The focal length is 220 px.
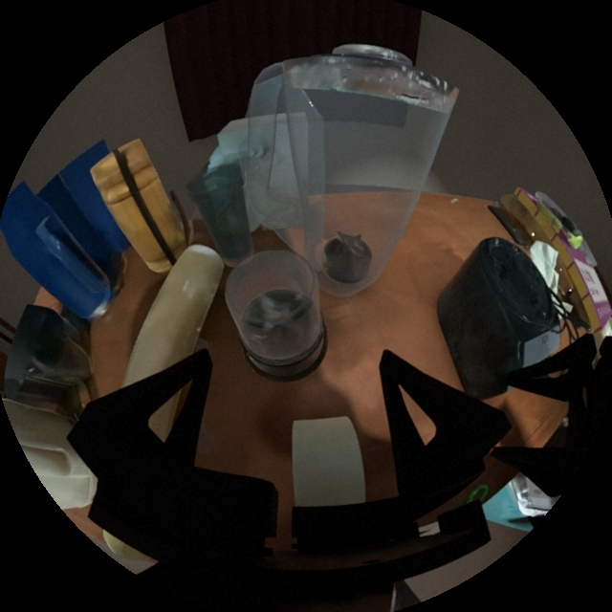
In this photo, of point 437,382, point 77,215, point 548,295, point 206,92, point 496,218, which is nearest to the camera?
point 437,382

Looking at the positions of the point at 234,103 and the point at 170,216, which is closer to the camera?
the point at 170,216

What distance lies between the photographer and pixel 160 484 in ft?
0.10

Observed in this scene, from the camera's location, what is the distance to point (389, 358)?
0.10 m

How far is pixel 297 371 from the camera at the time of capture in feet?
0.72

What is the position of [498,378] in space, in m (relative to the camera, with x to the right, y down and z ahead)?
(0.195, 0.073, 0.153)

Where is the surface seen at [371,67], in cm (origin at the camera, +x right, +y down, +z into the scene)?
(3.5, -12.8, 6.3)

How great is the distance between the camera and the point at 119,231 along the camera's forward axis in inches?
12.01

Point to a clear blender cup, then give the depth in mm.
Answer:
[290,322], 142 mm

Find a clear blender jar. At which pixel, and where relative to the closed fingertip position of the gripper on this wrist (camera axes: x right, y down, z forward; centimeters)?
(380, 120), offset (5.2, -14.2, -2.4)

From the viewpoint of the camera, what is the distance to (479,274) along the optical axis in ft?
0.59

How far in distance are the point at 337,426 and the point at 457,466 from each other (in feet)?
0.33

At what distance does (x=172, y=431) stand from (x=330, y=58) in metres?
0.22

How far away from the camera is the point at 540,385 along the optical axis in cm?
9.1

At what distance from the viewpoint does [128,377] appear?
15.8 cm

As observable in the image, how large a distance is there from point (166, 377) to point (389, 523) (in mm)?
112

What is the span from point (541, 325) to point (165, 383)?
30.4 centimetres

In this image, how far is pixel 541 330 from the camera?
0.439 ft

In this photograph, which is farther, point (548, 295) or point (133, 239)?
point (133, 239)
